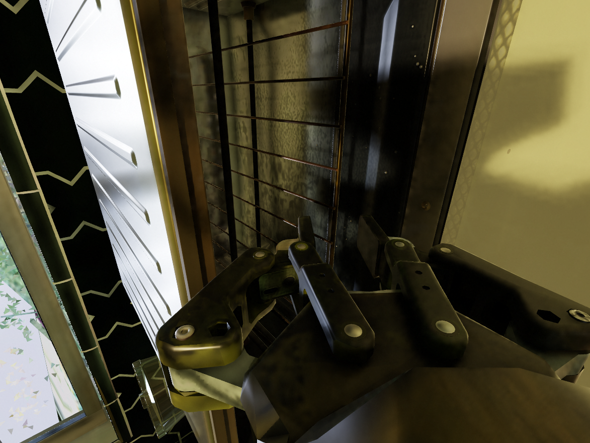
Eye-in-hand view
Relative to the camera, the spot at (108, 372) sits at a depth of 57.6cm.
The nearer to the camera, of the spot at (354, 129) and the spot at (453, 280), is the spot at (453, 280).
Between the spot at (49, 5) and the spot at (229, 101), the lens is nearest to the spot at (49, 5).
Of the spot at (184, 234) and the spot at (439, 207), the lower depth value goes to the spot at (184, 234).
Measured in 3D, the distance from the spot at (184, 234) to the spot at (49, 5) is 22.9cm.
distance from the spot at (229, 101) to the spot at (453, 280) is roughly 36.3cm
